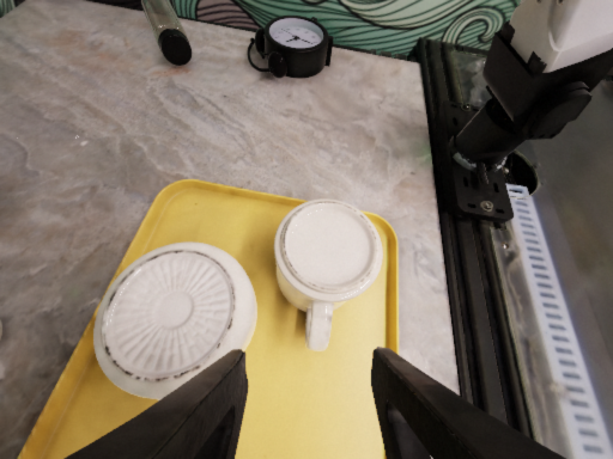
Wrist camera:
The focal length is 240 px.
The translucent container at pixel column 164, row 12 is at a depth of 351 mm.
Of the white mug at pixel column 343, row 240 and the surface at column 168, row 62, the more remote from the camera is the surface at column 168, row 62.
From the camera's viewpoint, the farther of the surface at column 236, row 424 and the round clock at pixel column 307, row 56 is the round clock at pixel column 307, row 56.
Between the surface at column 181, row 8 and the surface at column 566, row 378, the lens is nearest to the surface at column 566, row 378.
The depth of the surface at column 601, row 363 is 236 mm.
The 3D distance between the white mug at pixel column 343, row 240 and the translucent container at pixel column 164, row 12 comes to 442 mm.
